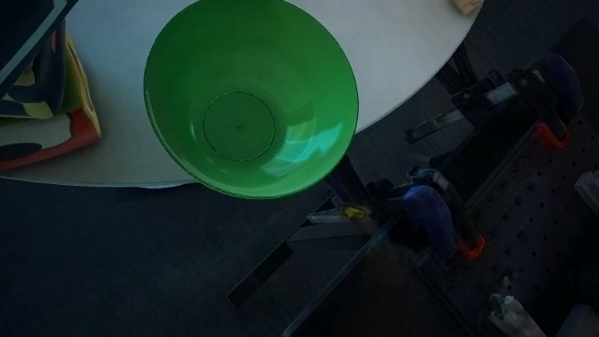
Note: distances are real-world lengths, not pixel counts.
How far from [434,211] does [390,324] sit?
12.0 centimetres

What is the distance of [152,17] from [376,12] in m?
0.228

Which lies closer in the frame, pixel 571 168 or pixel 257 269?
pixel 571 168

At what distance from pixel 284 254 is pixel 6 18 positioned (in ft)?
3.934

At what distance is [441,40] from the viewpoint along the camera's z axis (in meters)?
0.457

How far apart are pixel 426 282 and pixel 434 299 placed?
0.75 inches

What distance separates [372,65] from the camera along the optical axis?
42.2 centimetres

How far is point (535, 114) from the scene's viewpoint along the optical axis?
0.500m

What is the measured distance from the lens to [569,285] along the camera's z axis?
42.7 cm

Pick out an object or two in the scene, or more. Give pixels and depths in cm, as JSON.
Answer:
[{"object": "green bowl", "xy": [223, 106], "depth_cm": 36.2}]

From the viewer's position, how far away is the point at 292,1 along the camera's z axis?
40.9 cm

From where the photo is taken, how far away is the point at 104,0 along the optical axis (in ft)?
1.157

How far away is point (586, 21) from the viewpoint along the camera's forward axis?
0.563 m

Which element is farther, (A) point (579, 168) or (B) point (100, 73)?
(A) point (579, 168)

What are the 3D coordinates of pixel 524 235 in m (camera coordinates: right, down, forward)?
(0.245, 0.073, 0.444)

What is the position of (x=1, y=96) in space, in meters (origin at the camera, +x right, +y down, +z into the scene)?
(-0.120, -0.029, 0.165)

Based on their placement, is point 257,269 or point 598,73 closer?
point 598,73

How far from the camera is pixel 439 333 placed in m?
0.405
